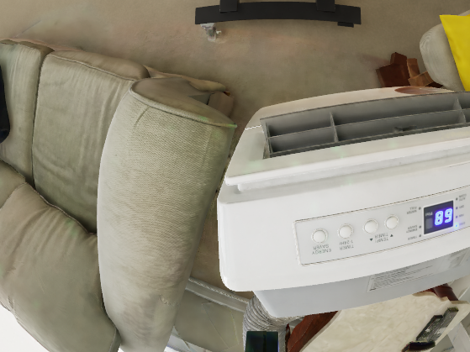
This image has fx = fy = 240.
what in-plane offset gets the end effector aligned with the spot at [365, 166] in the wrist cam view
0.101 meters to the right; 0.044 meters up

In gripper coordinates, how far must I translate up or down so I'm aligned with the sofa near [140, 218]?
0.067 meters down

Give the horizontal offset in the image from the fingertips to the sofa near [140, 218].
0.218 meters to the left

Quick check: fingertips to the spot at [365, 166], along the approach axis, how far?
0.164 meters

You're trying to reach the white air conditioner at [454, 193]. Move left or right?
right

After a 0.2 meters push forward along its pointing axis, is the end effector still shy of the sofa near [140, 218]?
yes

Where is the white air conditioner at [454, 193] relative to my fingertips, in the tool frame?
0.199 meters to the right; 0.022 meters up; 0.130 meters forward

